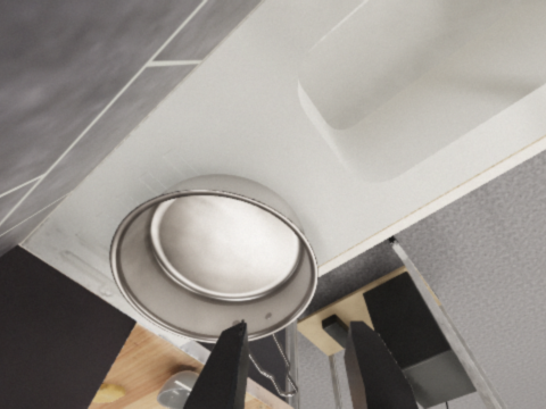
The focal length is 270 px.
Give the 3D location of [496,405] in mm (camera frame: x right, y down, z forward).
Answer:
(395, 354, 458)

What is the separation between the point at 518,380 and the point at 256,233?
1781 millimetres

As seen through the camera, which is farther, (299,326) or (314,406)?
(314,406)

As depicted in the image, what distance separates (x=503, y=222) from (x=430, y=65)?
0.893 metres

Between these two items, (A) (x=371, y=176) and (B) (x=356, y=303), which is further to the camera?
(B) (x=356, y=303)

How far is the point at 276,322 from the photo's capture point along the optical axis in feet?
0.493

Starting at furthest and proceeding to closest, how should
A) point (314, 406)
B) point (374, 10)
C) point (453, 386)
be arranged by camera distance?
point (314, 406) > point (453, 386) > point (374, 10)

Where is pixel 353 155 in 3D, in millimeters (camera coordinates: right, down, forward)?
(51, -32, 170)

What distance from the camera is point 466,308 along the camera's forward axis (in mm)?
1008

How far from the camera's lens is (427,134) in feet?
0.466

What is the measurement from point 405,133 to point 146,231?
6.23 inches

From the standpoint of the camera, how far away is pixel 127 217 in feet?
0.383

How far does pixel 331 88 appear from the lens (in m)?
0.205

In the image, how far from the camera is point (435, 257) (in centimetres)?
89.8

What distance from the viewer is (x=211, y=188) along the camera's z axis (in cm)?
11.8

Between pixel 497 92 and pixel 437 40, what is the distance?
86 millimetres

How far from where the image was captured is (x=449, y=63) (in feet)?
0.600
